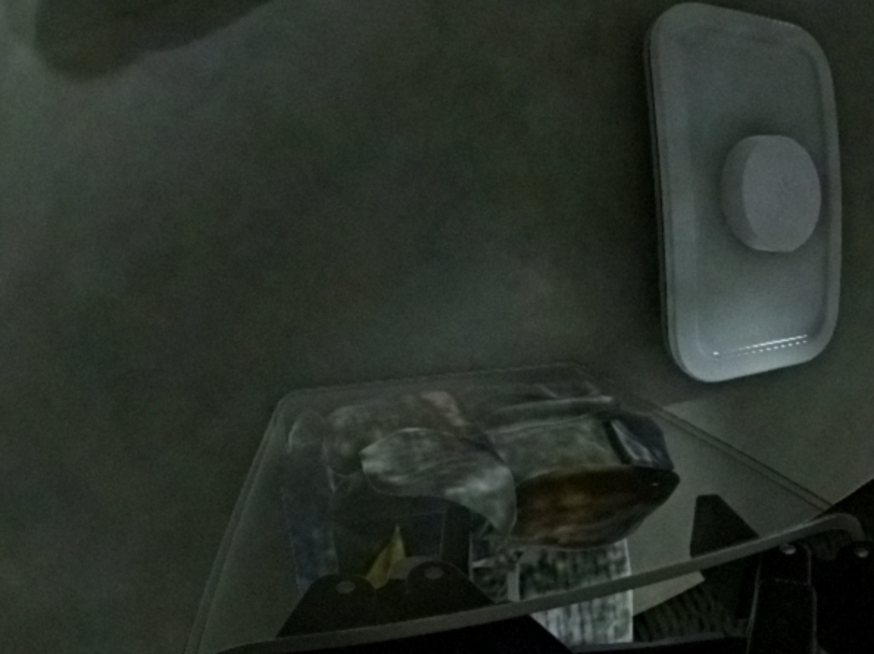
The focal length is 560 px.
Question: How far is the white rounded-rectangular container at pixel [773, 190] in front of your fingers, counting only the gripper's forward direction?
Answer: 5.5 centimetres

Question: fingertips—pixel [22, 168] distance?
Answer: 24.7 centimetres

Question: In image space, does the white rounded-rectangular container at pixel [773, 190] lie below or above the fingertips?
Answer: above

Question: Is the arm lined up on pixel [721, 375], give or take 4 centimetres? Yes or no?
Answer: no

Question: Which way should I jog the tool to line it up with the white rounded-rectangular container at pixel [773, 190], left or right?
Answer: right

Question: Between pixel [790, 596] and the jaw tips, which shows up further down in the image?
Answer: pixel [790, 596]

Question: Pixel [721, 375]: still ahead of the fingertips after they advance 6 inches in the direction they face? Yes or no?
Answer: no

